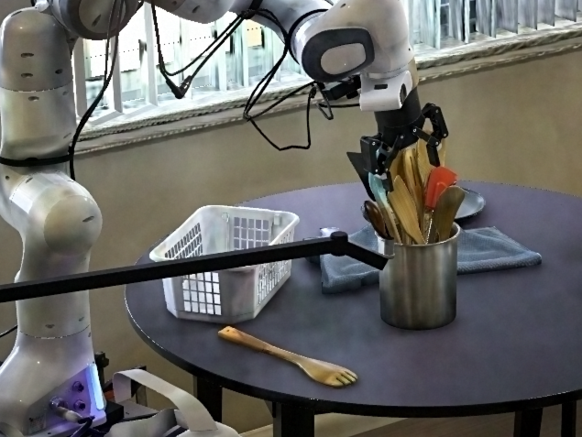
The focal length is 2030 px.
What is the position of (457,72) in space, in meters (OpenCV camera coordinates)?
(0.377, -0.330, 4.598)

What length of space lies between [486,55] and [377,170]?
1454mm

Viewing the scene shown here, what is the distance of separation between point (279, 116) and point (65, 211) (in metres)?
1.504

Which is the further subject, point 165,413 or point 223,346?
point 223,346

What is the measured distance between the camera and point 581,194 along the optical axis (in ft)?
16.160

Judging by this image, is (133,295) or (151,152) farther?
(151,152)

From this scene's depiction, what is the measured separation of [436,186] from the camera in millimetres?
3505

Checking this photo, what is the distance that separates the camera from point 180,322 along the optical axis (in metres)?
3.500

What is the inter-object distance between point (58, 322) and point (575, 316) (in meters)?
0.941

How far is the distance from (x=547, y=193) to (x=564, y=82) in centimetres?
79.3

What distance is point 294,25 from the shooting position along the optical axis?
10.228ft

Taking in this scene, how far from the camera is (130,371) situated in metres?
3.036

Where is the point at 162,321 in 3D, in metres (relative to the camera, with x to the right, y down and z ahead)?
(-0.222, 0.177, 3.509)

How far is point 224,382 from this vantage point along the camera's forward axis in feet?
10.792

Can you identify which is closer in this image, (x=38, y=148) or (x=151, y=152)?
(x=38, y=148)

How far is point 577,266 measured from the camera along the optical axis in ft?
12.129

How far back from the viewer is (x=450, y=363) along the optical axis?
3.319 metres
